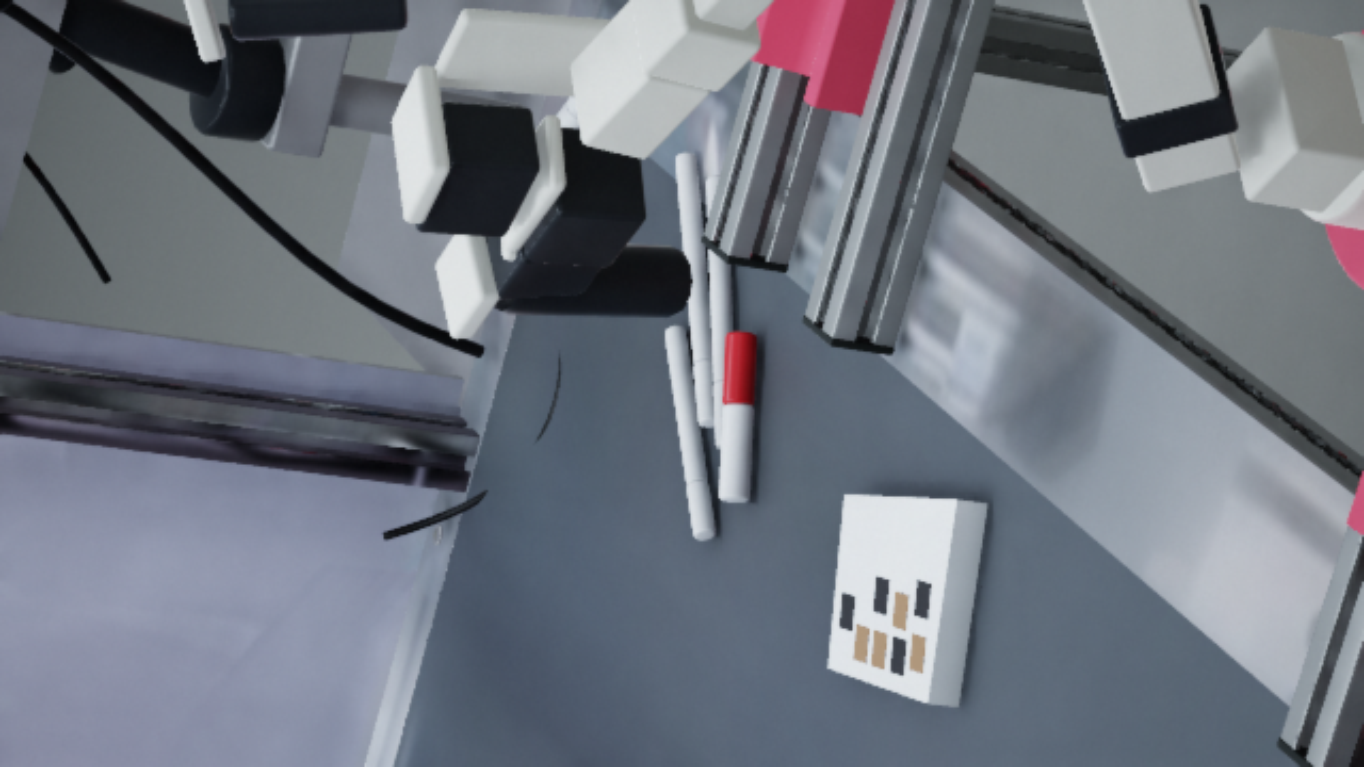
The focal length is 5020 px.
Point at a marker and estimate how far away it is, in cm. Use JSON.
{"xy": [742, 437], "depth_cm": 216.4}
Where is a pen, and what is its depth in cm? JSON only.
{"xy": [702, 493], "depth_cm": 219.5}
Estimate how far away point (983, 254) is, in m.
2.011
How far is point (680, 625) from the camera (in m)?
2.212
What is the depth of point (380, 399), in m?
2.459
